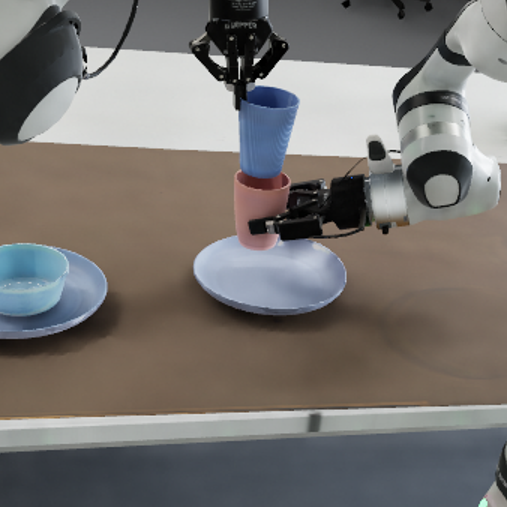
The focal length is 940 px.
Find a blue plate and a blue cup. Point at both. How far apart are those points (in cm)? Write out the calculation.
Blue plate: at (267, 281), depth ≈ 137.4 cm
Blue cup: at (255, 132), depth ≈ 124.6 cm
Gap across the image ≈ 20.0 cm
Depth gap = 137.4 - 124.6 = 12.8 cm
Distance = √(gap across the image² + depth gap²) = √(20.0² + 12.8²) = 23.7 cm
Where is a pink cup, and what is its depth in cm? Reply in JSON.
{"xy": [246, 204], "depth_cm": 130.0}
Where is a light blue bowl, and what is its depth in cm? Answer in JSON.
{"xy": [6, 291], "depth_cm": 117.2}
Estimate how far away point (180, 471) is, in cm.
209.1
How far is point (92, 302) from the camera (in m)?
1.256
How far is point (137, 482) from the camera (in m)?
2.044
